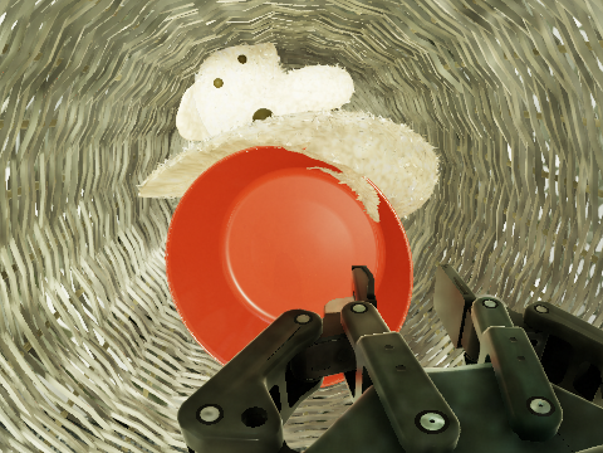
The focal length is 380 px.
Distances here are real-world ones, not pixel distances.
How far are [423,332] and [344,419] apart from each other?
15.7 centimetres

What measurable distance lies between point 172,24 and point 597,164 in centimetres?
18.0

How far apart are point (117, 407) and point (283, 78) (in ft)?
0.66

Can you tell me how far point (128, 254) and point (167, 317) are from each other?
45 millimetres

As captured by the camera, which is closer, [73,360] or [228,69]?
[73,360]

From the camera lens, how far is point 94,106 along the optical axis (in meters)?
0.14

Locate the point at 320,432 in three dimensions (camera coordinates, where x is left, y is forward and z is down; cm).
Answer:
(-0.9, 18.6, 11.3)

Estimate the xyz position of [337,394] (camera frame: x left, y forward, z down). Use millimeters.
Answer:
(-20, 211, 101)

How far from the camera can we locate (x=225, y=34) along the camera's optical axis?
0.601ft

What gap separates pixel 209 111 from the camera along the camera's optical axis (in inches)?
7.34

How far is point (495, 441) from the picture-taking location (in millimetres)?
63

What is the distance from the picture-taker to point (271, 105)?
0.21 m

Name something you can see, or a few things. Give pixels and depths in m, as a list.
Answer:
- wicker basket [136, 120]: 0.189 m
- cream plush toy [219, 112]: 0.191 m

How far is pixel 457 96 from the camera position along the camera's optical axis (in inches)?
6.62

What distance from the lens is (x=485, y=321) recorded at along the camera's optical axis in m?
0.11

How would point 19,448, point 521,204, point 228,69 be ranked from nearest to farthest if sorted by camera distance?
point 19,448 < point 521,204 < point 228,69

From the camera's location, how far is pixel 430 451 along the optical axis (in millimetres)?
59

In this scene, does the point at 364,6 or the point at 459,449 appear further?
the point at 364,6
